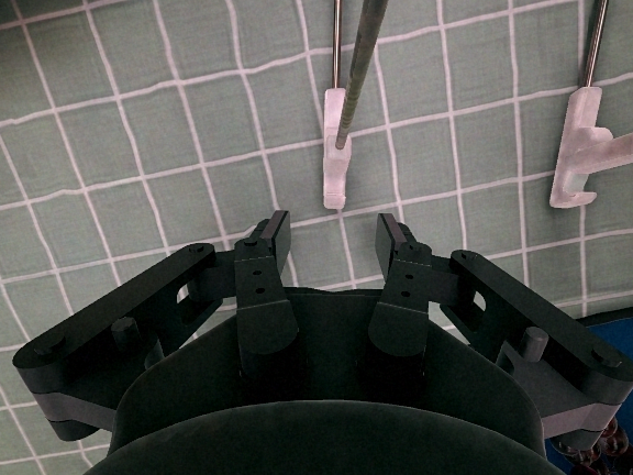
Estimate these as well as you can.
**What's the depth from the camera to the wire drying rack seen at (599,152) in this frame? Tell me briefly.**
Roughly 141 mm from the viewpoint.

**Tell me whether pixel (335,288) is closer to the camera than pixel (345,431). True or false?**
False.

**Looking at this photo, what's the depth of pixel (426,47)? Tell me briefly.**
Approximately 162 mm.

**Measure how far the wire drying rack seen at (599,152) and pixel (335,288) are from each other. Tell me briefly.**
It comes to 166 mm.

